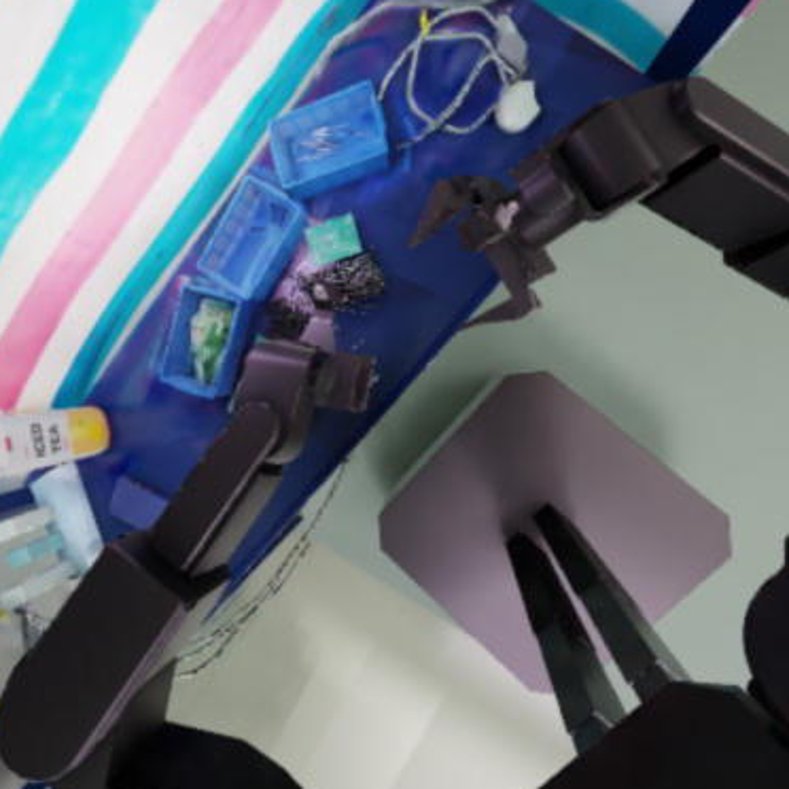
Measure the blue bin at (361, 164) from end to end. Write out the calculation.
Physical size ≈ 14.8 cm
Edges: (273, 165), (383, 121)
Size in the image = √((383 - 273)² + (165 - 121)²) = 118 px
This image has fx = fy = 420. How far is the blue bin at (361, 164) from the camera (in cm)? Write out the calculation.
Distance = focal length × physical size / size in the image = 420 × 14.8 / 118 = 52.7 cm
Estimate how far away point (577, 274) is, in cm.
118.2
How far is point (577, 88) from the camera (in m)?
0.505
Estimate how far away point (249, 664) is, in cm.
146.7
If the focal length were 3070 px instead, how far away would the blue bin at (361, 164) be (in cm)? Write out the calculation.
Distance = focal length × physical size / size in the image = 3070 × 14.8 / 118 = 385.1 cm
